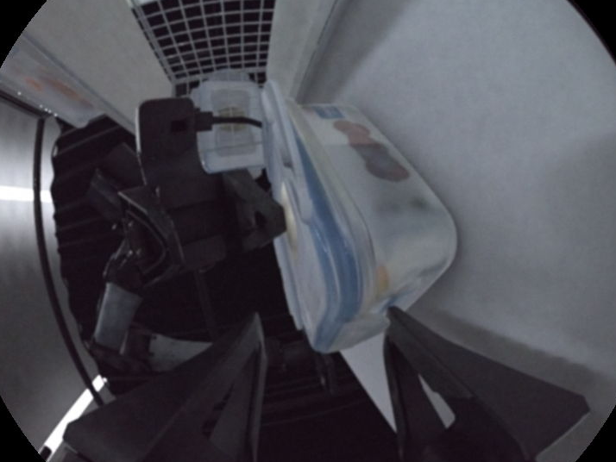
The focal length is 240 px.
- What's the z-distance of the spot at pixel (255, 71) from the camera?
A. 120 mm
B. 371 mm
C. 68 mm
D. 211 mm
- B. 371 mm
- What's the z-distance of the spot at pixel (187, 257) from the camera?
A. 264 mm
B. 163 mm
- B. 163 mm
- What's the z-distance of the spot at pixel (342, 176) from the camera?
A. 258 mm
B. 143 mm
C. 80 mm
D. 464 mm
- C. 80 mm
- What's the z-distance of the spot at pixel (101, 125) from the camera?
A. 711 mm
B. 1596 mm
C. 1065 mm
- C. 1065 mm
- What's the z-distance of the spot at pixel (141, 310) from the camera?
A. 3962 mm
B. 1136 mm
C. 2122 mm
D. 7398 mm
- B. 1136 mm
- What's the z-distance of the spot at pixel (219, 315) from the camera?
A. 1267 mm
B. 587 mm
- A. 1267 mm
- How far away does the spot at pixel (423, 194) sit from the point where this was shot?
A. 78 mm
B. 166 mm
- A. 78 mm
